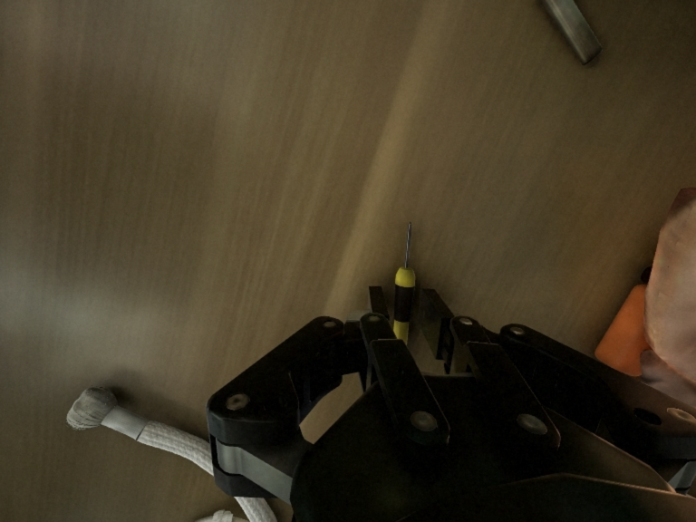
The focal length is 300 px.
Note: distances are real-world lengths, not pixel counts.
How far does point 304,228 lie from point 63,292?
14.3cm

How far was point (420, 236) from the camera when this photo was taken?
168 mm

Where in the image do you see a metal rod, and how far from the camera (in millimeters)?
(575, 34), 139 millimeters

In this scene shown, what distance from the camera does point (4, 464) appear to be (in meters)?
0.205

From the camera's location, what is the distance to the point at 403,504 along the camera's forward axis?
5.8 centimetres

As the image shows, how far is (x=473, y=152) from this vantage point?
6.16 inches

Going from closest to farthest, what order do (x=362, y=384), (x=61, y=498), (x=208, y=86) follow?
(x=362, y=384) → (x=208, y=86) → (x=61, y=498)

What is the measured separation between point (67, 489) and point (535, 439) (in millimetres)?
305

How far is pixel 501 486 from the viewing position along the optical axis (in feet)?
0.130

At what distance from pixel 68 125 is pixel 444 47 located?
0.187 m

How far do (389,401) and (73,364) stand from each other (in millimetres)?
211

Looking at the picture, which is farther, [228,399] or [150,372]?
[150,372]

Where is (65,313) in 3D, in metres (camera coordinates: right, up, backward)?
(-0.165, -0.030, -0.176)

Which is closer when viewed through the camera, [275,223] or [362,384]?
[362,384]

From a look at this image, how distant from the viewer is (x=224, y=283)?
173mm

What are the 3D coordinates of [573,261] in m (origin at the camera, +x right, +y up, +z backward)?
(0.129, 0.000, -0.174)

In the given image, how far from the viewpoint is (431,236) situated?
168 mm

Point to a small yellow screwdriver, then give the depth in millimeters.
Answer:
(400, 330), 172 millimeters

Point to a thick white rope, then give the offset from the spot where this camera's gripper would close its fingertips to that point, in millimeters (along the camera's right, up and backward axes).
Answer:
(164,436), offset (-142, -83, -13)

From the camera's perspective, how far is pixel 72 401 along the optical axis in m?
0.193
